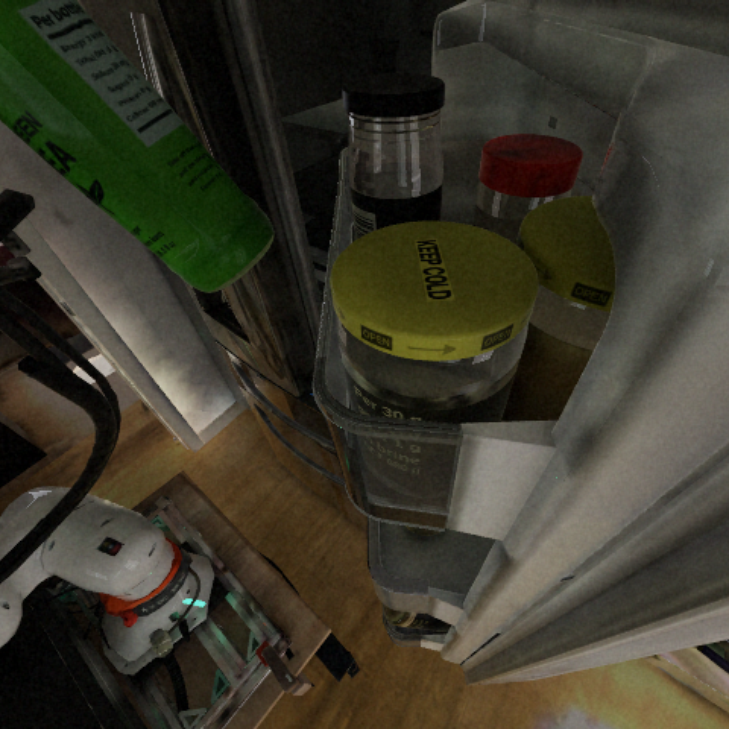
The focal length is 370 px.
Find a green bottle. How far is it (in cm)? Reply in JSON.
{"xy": [37, 72], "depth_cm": 15.0}
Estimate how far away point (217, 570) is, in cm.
85.9
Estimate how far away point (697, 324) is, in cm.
7.3
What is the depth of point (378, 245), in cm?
15.8
